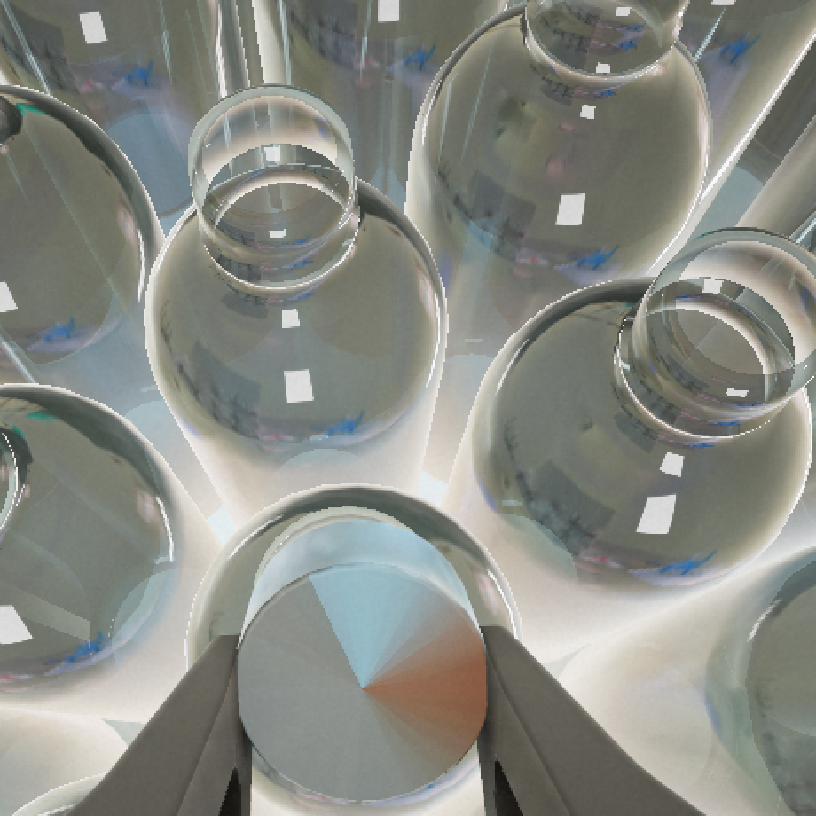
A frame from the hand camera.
How far left/right must the TCP travel to sit in line with the transparent bottle seen at <630, 385>?
[A] 4cm to the left
[B] 4cm to the right
=> [B] 4cm to the right
What's the remaining forward stroke to the transparent bottle seen at <630, 385>?
[A] 7cm
[B] 10cm
[C] 5cm
=> [C] 5cm
